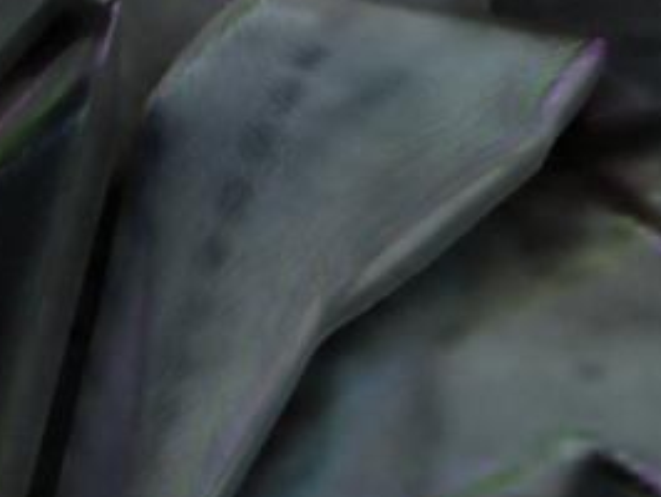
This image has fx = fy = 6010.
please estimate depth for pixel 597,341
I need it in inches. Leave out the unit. 25.9
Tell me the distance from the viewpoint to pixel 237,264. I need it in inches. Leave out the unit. 25.4
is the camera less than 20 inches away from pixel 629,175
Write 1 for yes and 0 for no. 0
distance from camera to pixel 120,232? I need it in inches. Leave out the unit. 25.7
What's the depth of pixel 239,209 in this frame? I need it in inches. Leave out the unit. 25.7
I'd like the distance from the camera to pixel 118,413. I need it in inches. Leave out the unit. 24.7
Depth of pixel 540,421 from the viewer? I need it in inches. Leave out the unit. 25.4
